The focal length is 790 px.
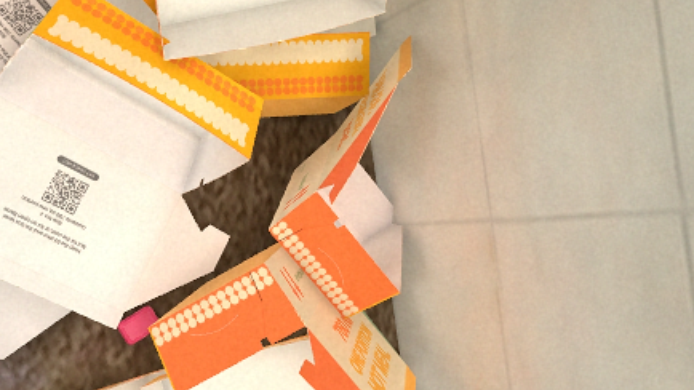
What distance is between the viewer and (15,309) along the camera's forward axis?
656 millimetres

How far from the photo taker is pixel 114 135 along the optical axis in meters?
0.645

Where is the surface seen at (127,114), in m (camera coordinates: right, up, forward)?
(-0.182, 0.067, 0.653)

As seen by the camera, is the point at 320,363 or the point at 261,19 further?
the point at 261,19

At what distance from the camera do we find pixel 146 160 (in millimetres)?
655

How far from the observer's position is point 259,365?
2.318 feet

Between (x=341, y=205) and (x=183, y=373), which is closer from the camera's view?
(x=183, y=373)

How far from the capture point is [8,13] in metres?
0.628

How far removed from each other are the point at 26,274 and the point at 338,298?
24.6 cm

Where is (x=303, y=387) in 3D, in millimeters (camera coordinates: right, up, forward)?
(-40, -174, 709)

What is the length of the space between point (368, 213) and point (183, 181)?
21.5cm

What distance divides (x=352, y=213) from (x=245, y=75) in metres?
0.212

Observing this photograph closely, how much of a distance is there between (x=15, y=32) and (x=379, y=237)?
1.255 feet

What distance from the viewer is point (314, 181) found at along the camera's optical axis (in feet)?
2.177

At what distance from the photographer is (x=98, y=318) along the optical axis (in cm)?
62.2

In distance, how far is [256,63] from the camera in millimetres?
659

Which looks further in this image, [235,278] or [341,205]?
[341,205]
